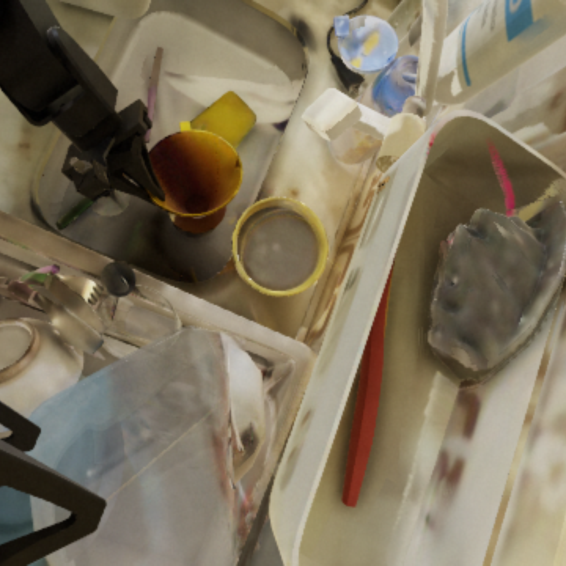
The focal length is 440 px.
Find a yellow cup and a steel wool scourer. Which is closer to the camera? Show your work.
Yellow cup: pixel (277, 255), depth ≈ 53.3 cm
Steel wool scourer: pixel (480, 304), depth ≈ 24.6 cm
Compare the depths: 24.6 < 53.3
Closer to the camera: steel wool scourer
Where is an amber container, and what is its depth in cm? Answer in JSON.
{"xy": [213, 173], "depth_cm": 59.3}
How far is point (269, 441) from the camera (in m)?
0.482
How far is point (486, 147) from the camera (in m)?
0.250
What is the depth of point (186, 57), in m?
0.721
